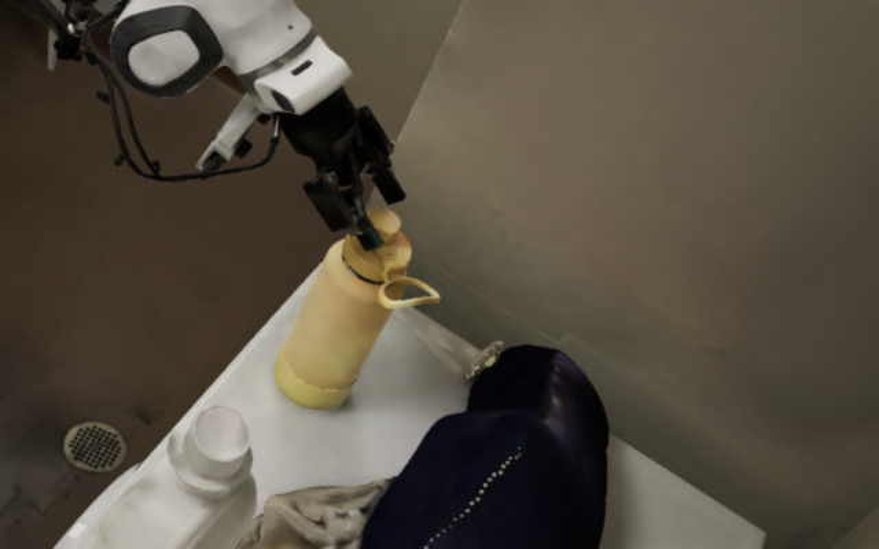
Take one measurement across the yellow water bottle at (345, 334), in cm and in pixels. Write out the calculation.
Real size ≈ 9.0 cm
Endpoints: (299, 311), (373, 348)
Size in pixels = sqrt((373 - 299)^2 + (348 - 311)^2) = 83 px
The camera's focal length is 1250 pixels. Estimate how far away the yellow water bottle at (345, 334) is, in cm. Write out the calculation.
Distance = focal length * real size / size in pixels = 1250 * 9.0 / 83 = 135.5 cm
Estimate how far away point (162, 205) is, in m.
3.157
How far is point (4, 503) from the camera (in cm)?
244.3
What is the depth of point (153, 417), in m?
2.710
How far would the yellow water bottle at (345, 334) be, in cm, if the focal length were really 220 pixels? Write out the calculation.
Distance = focal length * real size / size in pixels = 220 * 9.0 / 83 = 23.9 cm
